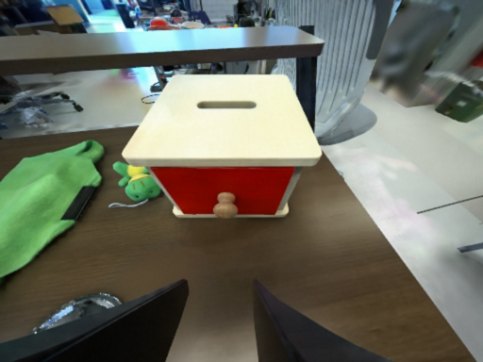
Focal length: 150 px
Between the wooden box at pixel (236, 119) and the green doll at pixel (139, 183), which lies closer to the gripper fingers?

The wooden box

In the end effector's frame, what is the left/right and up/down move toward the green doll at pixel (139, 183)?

0.116 m left, then 0.023 m up

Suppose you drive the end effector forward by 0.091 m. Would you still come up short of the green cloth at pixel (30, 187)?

Yes

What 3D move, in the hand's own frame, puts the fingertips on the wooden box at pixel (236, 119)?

0.008 m right, then 0.096 m up, then 0.082 m forward

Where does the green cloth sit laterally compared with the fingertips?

0.256 m left

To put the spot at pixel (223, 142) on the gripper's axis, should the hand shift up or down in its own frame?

Up

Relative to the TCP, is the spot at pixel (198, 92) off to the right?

No

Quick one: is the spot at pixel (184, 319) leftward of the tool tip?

Yes

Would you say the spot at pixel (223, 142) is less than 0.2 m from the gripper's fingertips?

Yes

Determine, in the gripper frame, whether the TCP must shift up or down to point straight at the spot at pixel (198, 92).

Up

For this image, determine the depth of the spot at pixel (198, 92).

0.166 m

